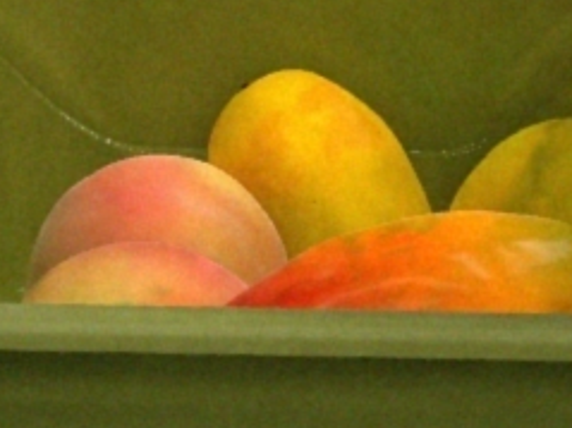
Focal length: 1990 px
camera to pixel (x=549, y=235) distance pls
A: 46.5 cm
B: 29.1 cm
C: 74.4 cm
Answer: A
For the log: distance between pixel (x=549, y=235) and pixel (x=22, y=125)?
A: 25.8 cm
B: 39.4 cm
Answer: A
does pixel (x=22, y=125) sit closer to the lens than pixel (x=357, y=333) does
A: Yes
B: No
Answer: B
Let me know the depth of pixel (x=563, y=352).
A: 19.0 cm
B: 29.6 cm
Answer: B
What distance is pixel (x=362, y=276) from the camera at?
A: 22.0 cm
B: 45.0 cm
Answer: B
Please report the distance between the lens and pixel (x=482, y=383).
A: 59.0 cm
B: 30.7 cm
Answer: B
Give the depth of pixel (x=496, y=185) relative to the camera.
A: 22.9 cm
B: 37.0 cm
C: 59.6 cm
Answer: C
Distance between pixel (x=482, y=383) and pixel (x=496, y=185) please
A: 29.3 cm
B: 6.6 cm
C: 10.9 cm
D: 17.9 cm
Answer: A
